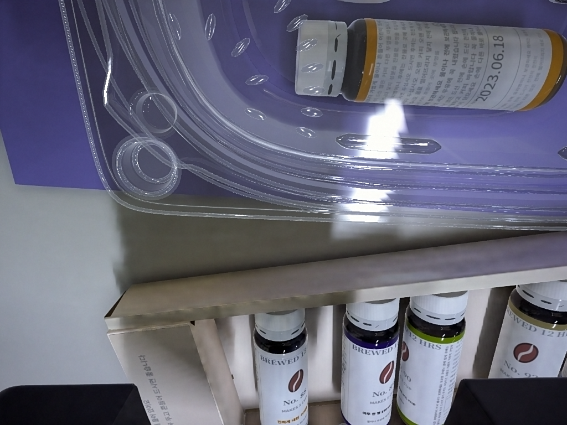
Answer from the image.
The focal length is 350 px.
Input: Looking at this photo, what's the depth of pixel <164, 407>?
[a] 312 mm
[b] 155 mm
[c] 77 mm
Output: [b] 155 mm
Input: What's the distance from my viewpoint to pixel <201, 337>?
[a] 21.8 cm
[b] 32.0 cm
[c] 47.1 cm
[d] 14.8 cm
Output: [d] 14.8 cm
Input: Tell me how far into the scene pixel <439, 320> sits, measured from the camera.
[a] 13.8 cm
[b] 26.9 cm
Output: [a] 13.8 cm
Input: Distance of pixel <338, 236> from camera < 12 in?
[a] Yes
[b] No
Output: [a] Yes
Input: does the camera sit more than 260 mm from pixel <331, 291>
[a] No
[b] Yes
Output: [a] No
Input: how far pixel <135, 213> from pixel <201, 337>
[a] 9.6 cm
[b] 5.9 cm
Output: [b] 5.9 cm
